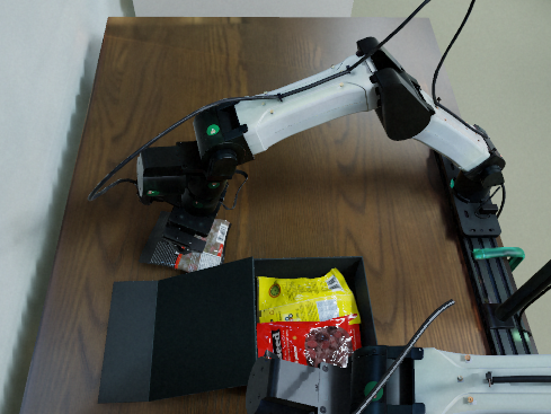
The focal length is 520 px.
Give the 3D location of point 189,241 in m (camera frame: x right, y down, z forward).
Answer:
(-0.132, 0.054, 0.808)

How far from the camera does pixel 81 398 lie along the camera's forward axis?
2.605 ft

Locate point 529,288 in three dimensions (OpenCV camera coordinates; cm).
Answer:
(37.1, 11.9, 77.9)

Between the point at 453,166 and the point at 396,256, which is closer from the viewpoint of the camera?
the point at 396,256

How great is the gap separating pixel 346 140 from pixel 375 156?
7.1 cm

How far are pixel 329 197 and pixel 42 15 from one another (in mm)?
685

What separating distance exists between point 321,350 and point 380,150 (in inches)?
18.21

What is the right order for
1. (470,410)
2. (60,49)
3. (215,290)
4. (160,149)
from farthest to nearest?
(60,49) > (215,290) > (160,149) > (470,410)

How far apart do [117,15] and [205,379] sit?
131.2 cm

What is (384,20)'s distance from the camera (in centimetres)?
134.1

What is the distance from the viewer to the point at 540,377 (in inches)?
16.04

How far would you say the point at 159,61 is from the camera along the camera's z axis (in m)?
1.222

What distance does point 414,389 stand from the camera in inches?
17.69

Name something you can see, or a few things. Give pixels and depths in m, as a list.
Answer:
- yellow snack bag [311, 306]: 0.848 m

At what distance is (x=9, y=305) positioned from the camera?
897mm

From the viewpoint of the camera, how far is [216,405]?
31.43 inches

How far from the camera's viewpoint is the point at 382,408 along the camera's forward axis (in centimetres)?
45.2

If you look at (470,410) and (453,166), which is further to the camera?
(453,166)
